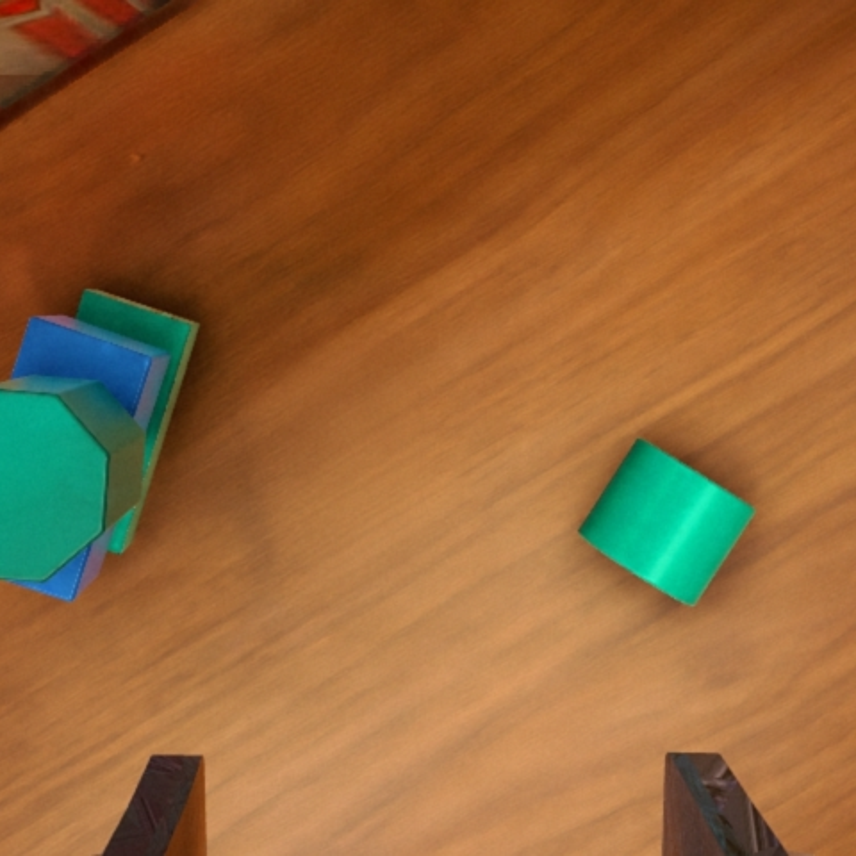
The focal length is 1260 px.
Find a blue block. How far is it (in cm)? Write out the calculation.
Pixel: (56, 339)
Edge pixels: (21, 344), (158, 392)
Apparent size = √((158 - 21)² + (392 - 344)²) = 145 px
True size ≈ 3.5 cm
Distance from the camera = focal length · true size / apparent size = 1260 · 3.5 / 145 = 30.4 cm
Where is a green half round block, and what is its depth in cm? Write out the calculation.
Pixel: (669, 534)
Edge pixels: (607, 485), (723, 559)
Apparent size = √((723 - 607)² + (559 - 485)²) = 138 px
True size ≈ 3.4 cm
Distance from the camera = focal length · true size / apparent size = 1260 · 3.4 / 138 = 31.0 cm
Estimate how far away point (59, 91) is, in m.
0.320
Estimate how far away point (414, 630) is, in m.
0.335
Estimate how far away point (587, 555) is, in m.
0.333
